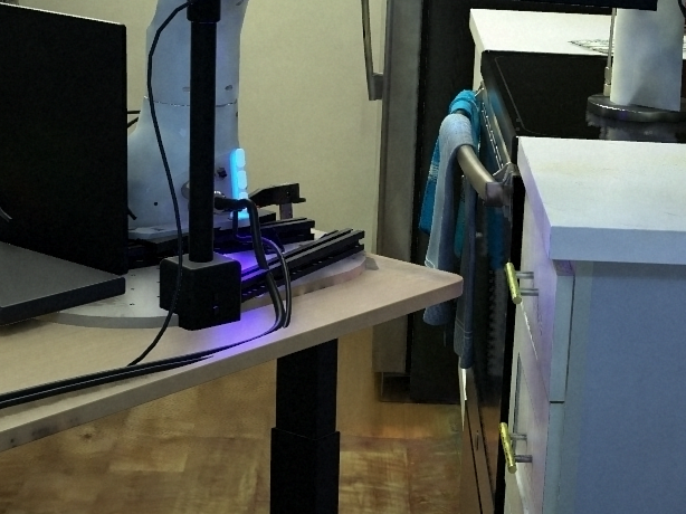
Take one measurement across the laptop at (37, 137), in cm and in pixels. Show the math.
True size: about 34.4 cm
Edge pixels: (5, 325), (59, 12)
Size in pixels = sqrt((59 - 5)^2 + (325 - 12)^2) = 318 px
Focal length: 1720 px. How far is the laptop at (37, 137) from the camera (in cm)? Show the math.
Depth = focal length * true size / size in pixels = 1720 * 34.4 / 318 = 186.1 cm
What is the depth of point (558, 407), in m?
1.992
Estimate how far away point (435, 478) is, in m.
3.536
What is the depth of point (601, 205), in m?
2.004
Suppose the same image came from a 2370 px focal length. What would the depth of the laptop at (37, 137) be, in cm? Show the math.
Depth = focal length * true size / size in pixels = 2370 * 34.4 / 318 = 256.4 cm
